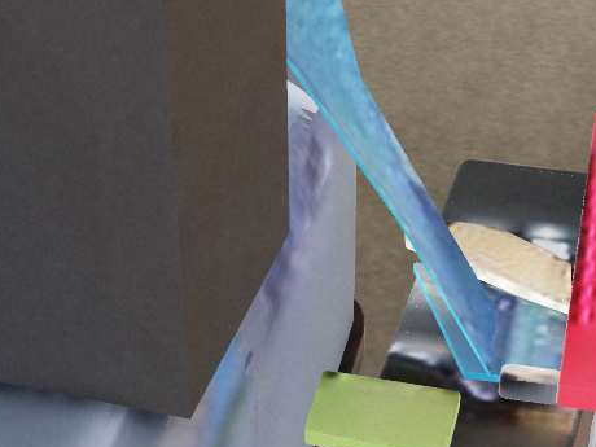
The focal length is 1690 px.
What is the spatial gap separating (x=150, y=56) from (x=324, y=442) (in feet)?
0.855

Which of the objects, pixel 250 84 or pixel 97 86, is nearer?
pixel 97 86

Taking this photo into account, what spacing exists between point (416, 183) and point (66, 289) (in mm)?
228

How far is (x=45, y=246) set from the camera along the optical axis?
0.672 metres

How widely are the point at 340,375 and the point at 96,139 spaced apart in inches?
9.51

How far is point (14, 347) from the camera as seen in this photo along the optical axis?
0.710 metres

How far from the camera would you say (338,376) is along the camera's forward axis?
2.715 ft

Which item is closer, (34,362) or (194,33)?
(194,33)

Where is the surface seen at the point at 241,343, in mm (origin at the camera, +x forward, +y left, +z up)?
(791, 26, -57)

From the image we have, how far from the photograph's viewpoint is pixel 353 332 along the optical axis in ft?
3.565

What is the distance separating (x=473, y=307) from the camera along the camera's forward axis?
0.836 m

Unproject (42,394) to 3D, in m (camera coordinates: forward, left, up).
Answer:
(0.727, 0.110, -0.074)

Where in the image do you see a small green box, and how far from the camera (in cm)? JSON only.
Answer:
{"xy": [362, 403], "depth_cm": 81.1}

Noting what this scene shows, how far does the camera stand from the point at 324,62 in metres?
0.828

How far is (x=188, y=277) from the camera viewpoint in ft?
2.196

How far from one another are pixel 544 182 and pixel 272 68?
29.4 cm

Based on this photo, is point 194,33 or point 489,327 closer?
point 194,33

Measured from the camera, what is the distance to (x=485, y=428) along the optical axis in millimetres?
811
